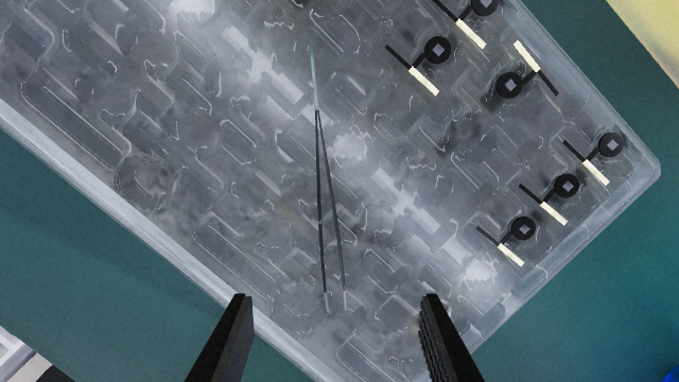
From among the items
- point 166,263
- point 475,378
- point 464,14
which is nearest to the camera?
point 475,378

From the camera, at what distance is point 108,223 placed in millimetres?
235

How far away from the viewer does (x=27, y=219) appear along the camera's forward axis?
23.2 cm

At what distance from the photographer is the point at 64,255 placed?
237 mm

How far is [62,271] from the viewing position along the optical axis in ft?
0.78

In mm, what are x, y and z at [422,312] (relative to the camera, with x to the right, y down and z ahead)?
(34, 50, 175)

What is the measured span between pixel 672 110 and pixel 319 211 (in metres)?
0.21

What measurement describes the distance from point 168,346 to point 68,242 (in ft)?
0.27

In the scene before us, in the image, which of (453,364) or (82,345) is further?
(82,345)

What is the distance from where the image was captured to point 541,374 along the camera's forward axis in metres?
0.27

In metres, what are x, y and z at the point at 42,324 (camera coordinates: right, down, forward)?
(-0.169, 0.076, 0.244)

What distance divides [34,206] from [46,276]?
0.132ft

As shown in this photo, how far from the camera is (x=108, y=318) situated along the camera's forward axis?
24.6cm

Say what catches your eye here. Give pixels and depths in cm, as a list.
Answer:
- black disc (525, 227): 24.1 cm

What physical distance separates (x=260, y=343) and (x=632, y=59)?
0.26 m

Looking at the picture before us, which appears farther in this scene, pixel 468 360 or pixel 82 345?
pixel 82 345

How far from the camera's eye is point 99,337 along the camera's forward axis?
248 millimetres

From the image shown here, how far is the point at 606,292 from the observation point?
0.26 metres
